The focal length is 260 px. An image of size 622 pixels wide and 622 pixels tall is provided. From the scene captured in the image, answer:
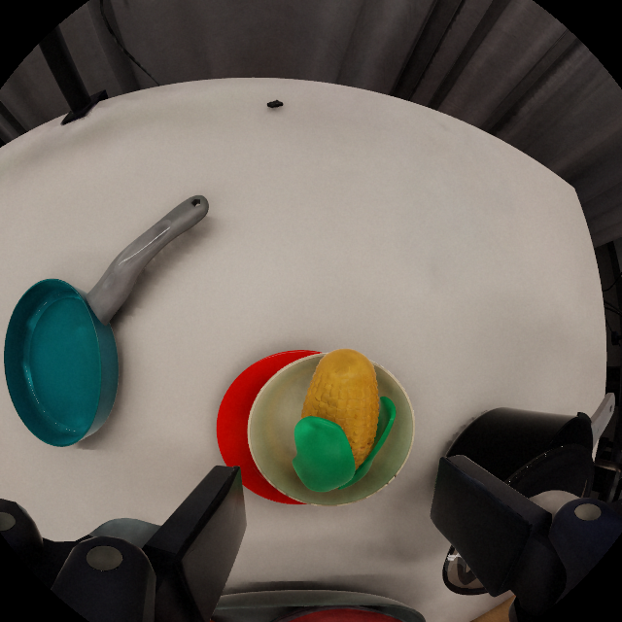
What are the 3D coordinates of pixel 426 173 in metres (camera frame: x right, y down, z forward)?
(0.100, -0.119, 0.192)

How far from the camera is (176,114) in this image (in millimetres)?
172

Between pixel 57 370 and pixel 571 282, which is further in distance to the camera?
pixel 571 282

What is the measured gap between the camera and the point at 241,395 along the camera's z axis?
0.455 ft

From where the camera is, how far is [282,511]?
13.8cm

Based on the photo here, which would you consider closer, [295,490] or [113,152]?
[295,490]

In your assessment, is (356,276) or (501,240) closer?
(356,276)

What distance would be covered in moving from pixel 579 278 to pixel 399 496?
0.34m

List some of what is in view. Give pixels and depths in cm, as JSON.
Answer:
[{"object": "yellow corn", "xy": [332, 397], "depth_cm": 9.9}, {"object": "teal frying pan", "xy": [52, 317], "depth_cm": 13.2}]

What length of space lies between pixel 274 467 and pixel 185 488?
73 mm

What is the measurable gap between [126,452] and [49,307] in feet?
0.41

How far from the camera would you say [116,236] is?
0.494 feet

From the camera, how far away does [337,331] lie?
0.528ft

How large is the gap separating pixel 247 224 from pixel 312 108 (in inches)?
5.30

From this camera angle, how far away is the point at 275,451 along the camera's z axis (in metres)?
0.13

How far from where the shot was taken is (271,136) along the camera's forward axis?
0.583 feet

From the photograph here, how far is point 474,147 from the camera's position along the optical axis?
21.1 cm

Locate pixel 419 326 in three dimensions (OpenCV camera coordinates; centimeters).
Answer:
(7.4, 1.0, 16.9)
